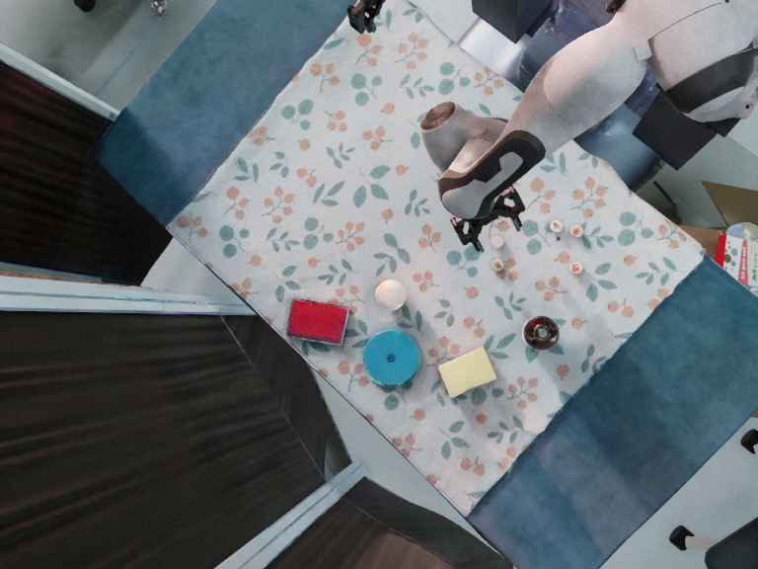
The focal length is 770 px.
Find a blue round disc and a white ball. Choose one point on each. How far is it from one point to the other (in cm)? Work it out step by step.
Blue round disc: at (402, 355), depth ~ 157.9 cm
White ball: at (394, 289), depth ~ 154.7 cm
Difference across the image ~ 13.5 cm
Depth difference = 157.9 - 154.7 = 3.2 cm
Total distance = sqrt(difference across the image**2 + depth difference**2) = sqrt(13.5**2 + 3.2**2) = 13.9 cm
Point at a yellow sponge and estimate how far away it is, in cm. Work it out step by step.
Position in the image: (455, 373)
Opposite edges: (444, 382), (490, 362)
Span in pixels = sqrt((490 - 444)**2 + (382 - 362)**2) = 50 px
Real span ~ 10.1 cm
Depth = focal length * real span / span in pixels = 770 * 10.1 / 50 = 155.5 cm
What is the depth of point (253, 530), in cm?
132.8
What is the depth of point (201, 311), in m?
1.64
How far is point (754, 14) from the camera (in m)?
0.95
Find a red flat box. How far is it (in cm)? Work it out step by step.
Position in the image: (317, 314)
Opposite edges: (288, 317), (345, 326)
Span in pixels = sqrt((345 - 288)**2 + (326 - 317)**2) = 58 px
Real span ~ 12.3 cm
Depth = focal length * real span / span in pixels = 770 * 12.3 / 58 = 163.3 cm
